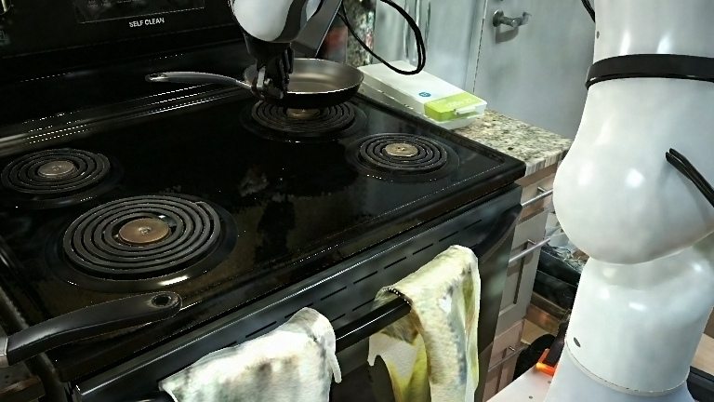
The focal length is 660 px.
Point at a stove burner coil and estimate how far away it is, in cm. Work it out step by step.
Location: (138, 236)
Endpoints: (64, 247), (220, 223)
Span in pixels = sqrt((220 - 64)**2 + (247 - 223)**2) = 158 px
Actual span ~ 18.9 cm
Distance from the camera = focal length * actual span / span in pixels = 660 * 18.9 / 158 = 78.9 cm
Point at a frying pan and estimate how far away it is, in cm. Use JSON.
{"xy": [311, 88], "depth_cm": 121.0}
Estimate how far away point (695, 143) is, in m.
0.448
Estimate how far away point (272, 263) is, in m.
0.794
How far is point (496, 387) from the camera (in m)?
1.584
